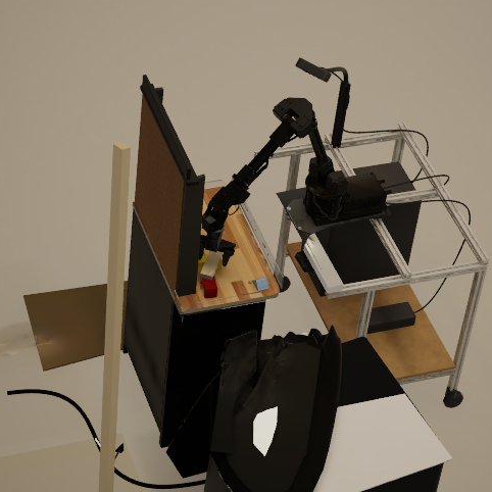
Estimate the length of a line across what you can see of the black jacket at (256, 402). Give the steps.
Real size ≈ 31.1 cm
Endpoints: (203, 391), (334, 419)
Size in pixels = √((334 − 203)² + (419 − 391)²) = 134 px
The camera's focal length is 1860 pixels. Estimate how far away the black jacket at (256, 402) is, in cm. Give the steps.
Depth = focal length × real size ÷ size in pixels = 1860 × 31.1 ÷ 134 = 431.7 cm
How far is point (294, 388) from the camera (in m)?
4.199
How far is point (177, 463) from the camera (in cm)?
437.8
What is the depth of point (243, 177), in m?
4.292
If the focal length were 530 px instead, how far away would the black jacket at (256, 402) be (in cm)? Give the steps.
Depth = focal length × real size ÷ size in pixels = 530 × 31.1 ÷ 134 = 123.0 cm
